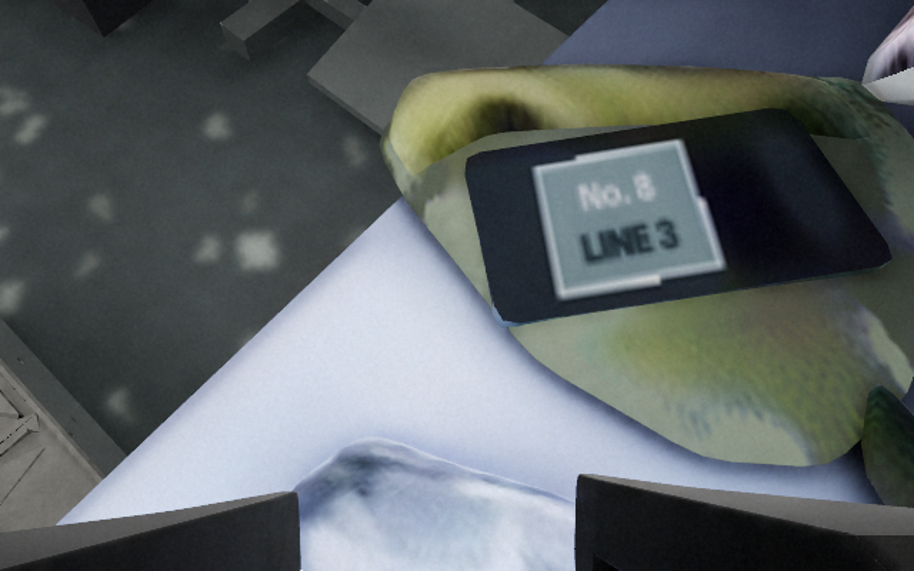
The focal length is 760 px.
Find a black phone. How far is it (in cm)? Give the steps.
Pixel: (634, 241)
Edges: (480, 242), (846, 186)
Size in pixels = sqrt((846 - 480)^2 + (242 - 186)^2) = 370 px
Physical size ≈ 14.7 cm
Depth = focal length * physical size / size in pixels = 760 * 14.7 / 370 = 30.2 cm
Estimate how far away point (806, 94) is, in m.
0.325
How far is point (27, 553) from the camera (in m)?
0.052
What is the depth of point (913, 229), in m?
0.300
